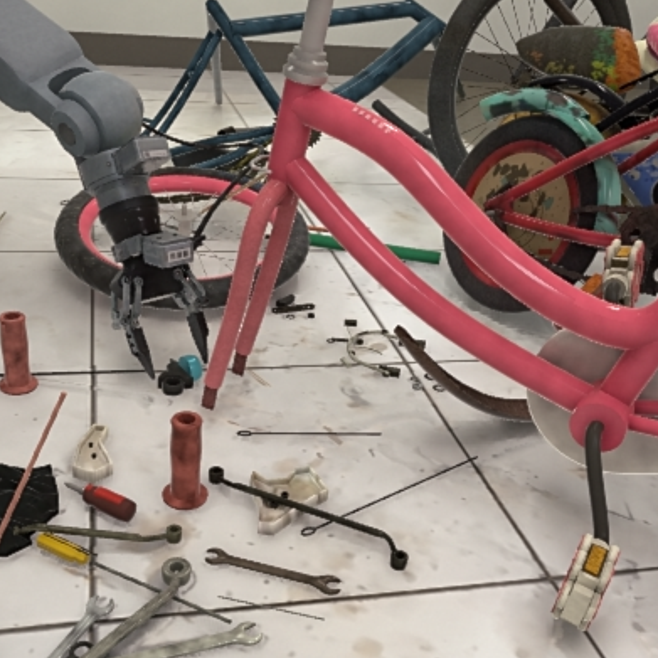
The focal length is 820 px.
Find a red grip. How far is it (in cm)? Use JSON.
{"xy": [189, 456], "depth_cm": 72.4}
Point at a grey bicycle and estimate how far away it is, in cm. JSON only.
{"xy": [593, 49], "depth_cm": 125.7}
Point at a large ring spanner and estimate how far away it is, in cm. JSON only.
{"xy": [177, 573], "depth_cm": 65.9}
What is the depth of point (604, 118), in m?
1.172
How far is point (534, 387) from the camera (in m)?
0.731
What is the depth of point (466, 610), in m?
0.663
